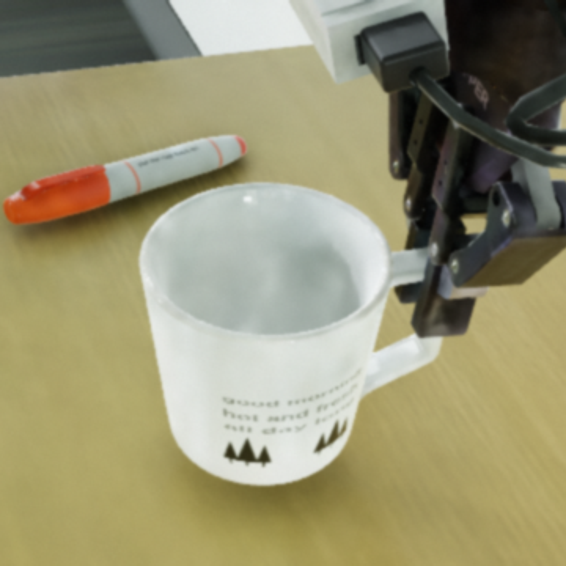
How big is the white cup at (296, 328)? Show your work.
True span ≈ 11.4 cm
Endpoints: (269, 182), (323, 466)
Span in the image = sqrt((323 - 269)^2 + (466 - 182)^2) = 289 px
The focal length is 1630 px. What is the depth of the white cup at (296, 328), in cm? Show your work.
Depth = focal length * true span / span in the image = 1630 * 11.4 / 289 = 64.3 cm
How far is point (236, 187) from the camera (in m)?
0.646
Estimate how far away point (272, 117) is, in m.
0.892
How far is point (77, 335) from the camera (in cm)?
73.2
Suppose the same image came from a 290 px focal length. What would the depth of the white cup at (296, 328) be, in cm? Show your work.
Depth = focal length * true span / span in the image = 290 * 11.4 / 289 = 11.4 cm
